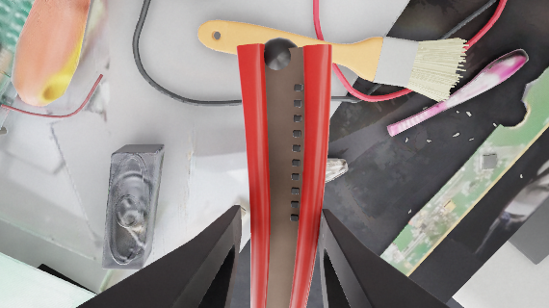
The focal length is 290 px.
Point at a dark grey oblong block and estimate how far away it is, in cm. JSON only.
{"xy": [141, 194], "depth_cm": 18.8}
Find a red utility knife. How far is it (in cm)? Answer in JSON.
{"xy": [288, 155], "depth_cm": 10.7}
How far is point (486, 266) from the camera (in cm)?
47.3
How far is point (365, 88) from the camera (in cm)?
23.1
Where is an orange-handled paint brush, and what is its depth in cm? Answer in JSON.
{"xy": [404, 64], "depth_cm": 19.1}
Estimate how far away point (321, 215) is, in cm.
10.9
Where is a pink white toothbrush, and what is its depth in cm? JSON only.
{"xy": [499, 74], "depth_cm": 21.5}
